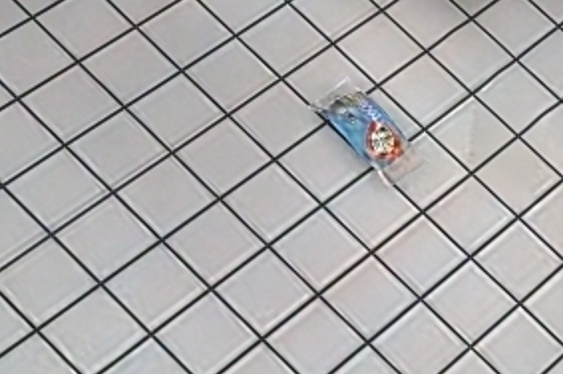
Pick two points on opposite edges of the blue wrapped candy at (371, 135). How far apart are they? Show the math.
Physical size ≈ 6.9 cm
Opposite edges: (328, 91), (409, 174)
Size in the image = √((409 - 328)² + (174 - 91)²) = 116 px
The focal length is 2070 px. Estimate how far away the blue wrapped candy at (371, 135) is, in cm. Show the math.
Depth = focal length · physical size / size in the image = 2070 · 6.9 / 116 = 123.1 cm
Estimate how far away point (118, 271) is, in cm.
109.5
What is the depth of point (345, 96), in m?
1.212
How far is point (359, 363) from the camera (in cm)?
111.2
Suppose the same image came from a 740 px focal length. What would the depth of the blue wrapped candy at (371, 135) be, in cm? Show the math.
Depth = focal length · physical size / size in the image = 740 · 6.9 / 116 = 44.0 cm
